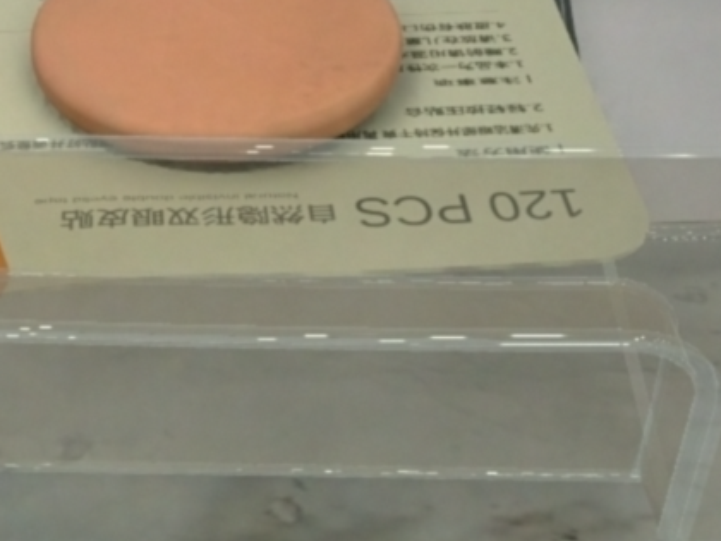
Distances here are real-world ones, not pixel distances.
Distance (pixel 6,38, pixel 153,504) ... 0.087 metres
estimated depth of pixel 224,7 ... 0.210 metres
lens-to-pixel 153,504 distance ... 0.250 metres
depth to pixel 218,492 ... 0.253 metres
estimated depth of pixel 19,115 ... 0.199 metres
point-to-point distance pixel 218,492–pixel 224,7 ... 0.090 metres
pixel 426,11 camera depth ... 0.226 metres
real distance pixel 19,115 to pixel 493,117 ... 0.068 metres
